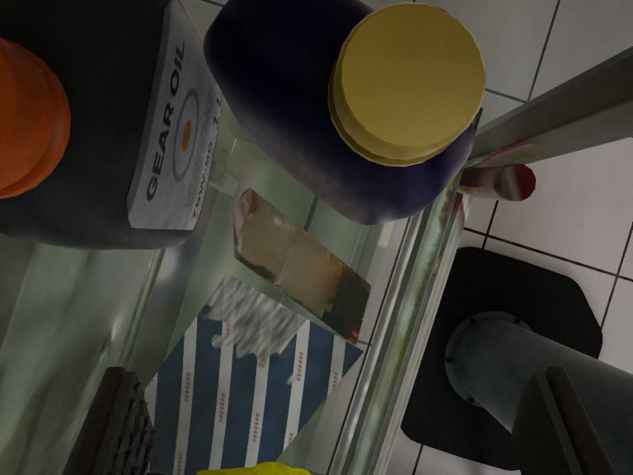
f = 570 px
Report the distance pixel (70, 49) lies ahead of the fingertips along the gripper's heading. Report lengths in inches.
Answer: Close to 3.9 in.
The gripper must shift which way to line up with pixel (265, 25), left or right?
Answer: Looks like left.
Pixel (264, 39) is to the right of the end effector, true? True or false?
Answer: False.
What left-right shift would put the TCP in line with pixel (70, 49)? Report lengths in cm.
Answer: Probably 8.0 cm to the left.
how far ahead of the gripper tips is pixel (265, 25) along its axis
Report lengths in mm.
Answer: 130 mm along the approach axis.
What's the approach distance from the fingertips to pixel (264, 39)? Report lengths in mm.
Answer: Around 126 mm to go.
